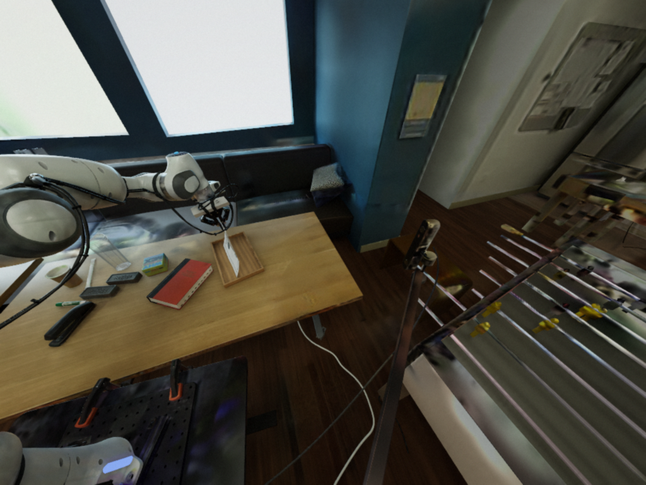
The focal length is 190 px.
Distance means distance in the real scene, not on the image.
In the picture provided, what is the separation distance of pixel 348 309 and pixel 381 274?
538 mm

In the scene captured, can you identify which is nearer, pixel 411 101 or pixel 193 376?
pixel 193 376

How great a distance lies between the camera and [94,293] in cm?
87.0

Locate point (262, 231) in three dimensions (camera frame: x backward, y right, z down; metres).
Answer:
(-1.255, -0.397, -0.073)

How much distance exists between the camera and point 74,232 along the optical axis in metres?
0.327

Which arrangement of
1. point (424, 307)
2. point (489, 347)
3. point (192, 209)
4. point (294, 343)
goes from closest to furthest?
point (424, 307) < point (192, 209) < point (489, 347) < point (294, 343)

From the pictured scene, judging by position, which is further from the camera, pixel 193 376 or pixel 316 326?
pixel 316 326

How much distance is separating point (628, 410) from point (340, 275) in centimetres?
109.1

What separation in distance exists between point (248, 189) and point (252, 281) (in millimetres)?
1463

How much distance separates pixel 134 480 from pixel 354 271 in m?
1.744

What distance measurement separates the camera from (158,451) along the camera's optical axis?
0.473m

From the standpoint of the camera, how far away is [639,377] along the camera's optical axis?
0.725 m

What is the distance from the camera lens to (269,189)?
2.184 metres

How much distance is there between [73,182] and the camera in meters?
0.372

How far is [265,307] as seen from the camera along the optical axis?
2.834 feet

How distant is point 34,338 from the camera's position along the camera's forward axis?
75.1 cm

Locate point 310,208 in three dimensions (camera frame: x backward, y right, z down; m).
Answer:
(-1.963, -0.133, -0.355)
